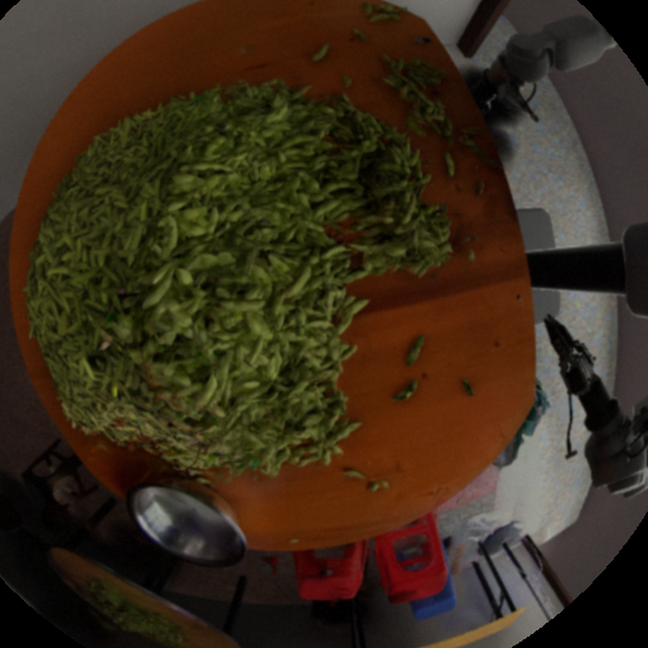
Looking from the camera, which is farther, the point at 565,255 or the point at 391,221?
the point at 565,255

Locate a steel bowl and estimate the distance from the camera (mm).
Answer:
(175,513), 470 mm

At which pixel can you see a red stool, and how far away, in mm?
(317, 571), 908 mm

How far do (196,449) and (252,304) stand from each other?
269 millimetres

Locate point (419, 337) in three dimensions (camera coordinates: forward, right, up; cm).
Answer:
(40.8, 14.3, -2.1)

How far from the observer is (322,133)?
13.07 inches

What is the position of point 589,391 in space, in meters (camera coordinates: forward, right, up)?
(0.280, 0.395, -0.110)

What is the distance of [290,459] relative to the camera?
0.44 meters

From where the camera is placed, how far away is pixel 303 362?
15.13 inches

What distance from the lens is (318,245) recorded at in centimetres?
35.9

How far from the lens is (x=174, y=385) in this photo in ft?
0.88

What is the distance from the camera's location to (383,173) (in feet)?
1.13

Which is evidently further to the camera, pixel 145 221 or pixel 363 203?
pixel 363 203

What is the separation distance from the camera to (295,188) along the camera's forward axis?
13.80 inches

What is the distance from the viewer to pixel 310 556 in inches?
38.80

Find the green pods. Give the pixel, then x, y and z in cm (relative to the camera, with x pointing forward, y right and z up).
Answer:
[436,115], at (34.3, 19.4, 33.0)

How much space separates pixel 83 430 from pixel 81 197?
488mm

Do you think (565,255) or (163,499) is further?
(565,255)

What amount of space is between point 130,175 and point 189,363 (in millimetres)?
285
